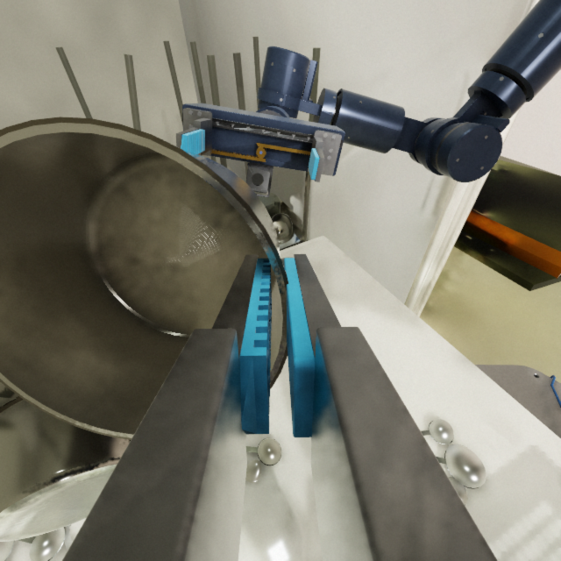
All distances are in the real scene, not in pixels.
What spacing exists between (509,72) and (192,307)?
20.67 inches

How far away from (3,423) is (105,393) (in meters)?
0.070

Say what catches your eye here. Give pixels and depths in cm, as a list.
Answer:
- measuring spoon [468,464]: 29.5 cm

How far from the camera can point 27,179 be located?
2.95 inches

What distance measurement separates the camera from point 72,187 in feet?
0.307

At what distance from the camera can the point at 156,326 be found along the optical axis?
131mm

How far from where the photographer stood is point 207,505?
0.022 meters

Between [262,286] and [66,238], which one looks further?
[66,238]

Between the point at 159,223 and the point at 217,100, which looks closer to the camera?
the point at 159,223

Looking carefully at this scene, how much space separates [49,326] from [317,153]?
198 mm

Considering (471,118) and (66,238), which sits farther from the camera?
(471,118)

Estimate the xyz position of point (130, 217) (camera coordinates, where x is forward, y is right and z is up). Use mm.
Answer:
(113, -59, 25)

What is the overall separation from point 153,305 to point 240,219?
0.056 meters

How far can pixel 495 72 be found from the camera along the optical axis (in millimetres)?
387

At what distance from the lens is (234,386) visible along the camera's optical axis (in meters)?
0.036

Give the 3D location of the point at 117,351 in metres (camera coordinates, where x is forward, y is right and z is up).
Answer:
(0.112, -0.063, -0.028)

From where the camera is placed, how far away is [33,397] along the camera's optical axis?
0.276 feet

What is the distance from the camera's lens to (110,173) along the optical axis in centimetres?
10.4
